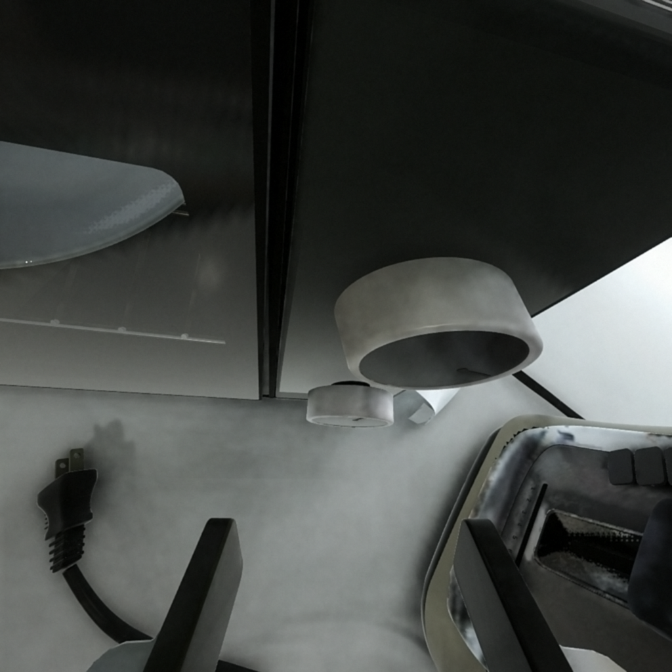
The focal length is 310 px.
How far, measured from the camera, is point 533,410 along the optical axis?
252 millimetres

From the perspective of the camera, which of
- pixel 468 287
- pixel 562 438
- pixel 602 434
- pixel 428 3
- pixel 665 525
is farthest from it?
pixel 562 438

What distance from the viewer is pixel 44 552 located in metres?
0.168

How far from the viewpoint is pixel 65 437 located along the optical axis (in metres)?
0.184

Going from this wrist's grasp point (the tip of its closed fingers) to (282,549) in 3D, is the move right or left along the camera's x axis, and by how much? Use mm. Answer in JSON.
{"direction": "left", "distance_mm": 37}

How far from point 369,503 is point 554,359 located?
0.655ft

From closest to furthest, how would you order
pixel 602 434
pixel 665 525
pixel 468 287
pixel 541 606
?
1. pixel 468 287
2. pixel 665 525
3. pixel 541 606
4. pixel 602 434

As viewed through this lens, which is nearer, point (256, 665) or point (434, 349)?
point (434, 349)

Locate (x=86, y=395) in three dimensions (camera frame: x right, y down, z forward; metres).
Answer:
(-0.154, 0.037, 0.192)

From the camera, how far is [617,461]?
0.482 feet

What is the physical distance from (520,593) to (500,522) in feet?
0.446

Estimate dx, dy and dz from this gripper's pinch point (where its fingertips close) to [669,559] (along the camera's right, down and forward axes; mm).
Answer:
(95, 11, 1)

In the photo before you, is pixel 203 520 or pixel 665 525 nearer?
pixel 665 525

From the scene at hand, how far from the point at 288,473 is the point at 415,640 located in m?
0.128

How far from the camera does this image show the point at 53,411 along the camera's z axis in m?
0.186

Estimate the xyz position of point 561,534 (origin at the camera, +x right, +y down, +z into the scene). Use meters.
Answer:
(0.109, 0.096, 0.150)

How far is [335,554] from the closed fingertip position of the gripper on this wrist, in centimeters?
13.3

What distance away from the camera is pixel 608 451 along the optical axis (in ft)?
0.518

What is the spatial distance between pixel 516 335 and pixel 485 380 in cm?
2.8

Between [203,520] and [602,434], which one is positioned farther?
[203,520]

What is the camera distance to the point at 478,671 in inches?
5.50

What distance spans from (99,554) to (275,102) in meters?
0.236

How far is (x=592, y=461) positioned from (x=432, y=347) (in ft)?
0.535

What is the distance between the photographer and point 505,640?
0.204 feet

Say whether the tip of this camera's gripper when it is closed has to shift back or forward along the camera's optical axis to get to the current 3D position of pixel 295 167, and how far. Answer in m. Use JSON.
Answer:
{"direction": "back", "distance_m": 0.038}

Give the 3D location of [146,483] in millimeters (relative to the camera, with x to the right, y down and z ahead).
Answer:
(-114, 88, 186)

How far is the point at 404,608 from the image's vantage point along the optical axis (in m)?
0.196
